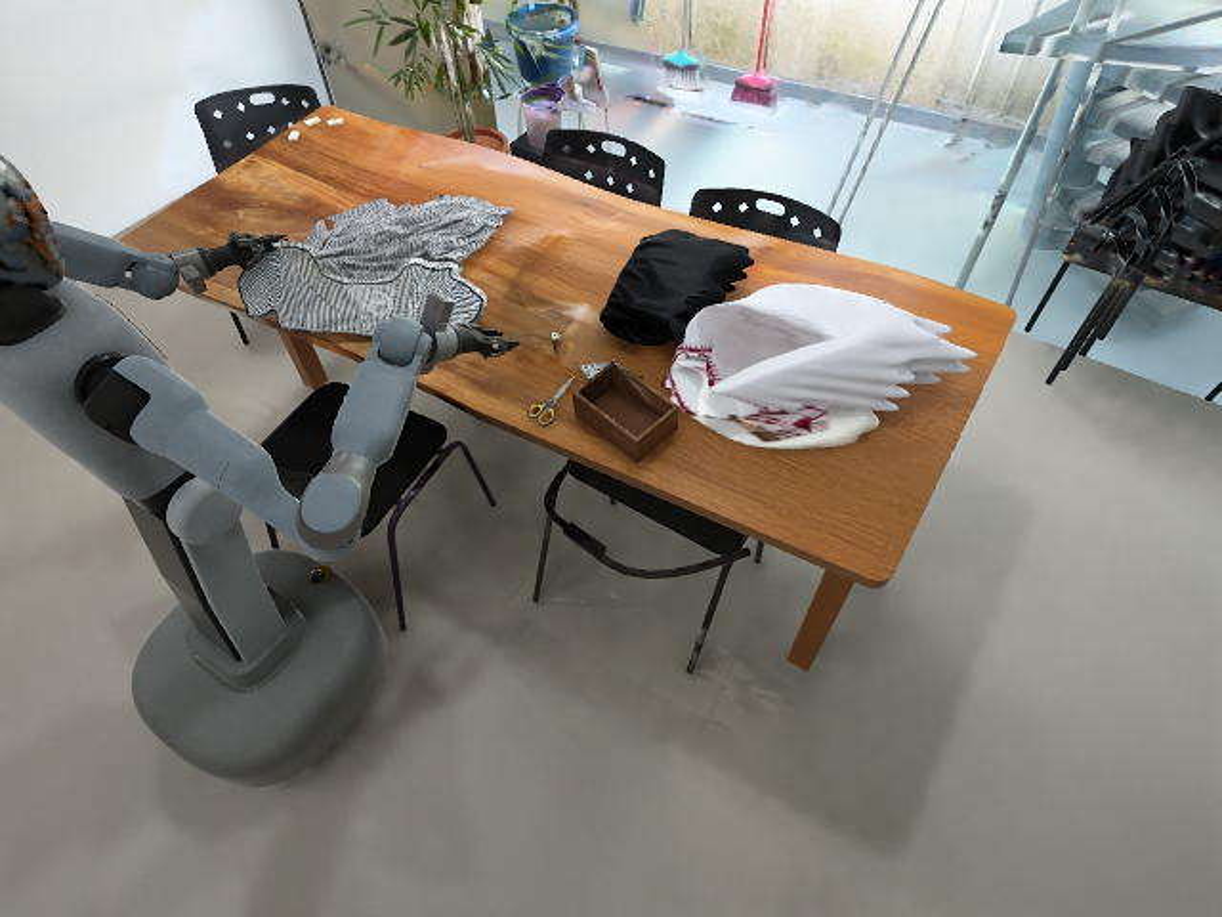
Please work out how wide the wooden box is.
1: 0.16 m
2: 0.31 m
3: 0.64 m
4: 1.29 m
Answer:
1: 0.16 m
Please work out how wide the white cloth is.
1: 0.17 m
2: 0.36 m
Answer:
2: 0.36 m
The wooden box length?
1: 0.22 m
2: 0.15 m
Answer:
1: 0.22 m
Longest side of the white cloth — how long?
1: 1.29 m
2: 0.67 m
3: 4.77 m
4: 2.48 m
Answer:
2: 0.67 m
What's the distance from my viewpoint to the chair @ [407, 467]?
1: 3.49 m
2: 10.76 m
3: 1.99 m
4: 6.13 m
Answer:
3: 1.99 m
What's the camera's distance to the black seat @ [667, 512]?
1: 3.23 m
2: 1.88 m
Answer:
2: 1.88 m
